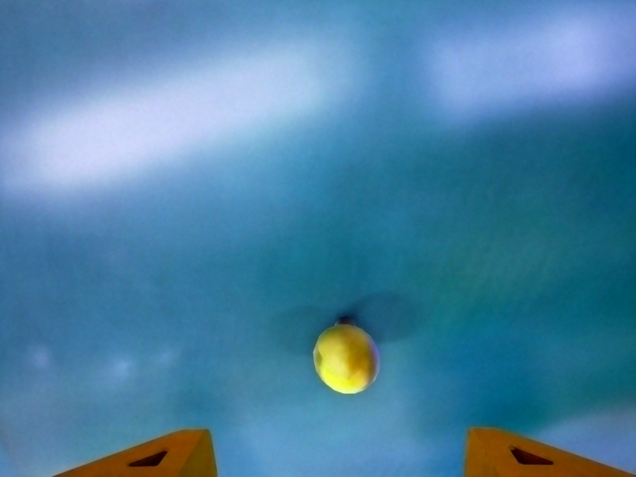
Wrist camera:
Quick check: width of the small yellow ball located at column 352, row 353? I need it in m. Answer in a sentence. Side to side, the width of the small yellow ball located at column 352, row 353 is about 0.021 meters.
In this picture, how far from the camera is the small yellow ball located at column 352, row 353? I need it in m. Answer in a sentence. Looking through the camera, the small yellow ball located at column 352, row 353 is about 0.150 meters away.
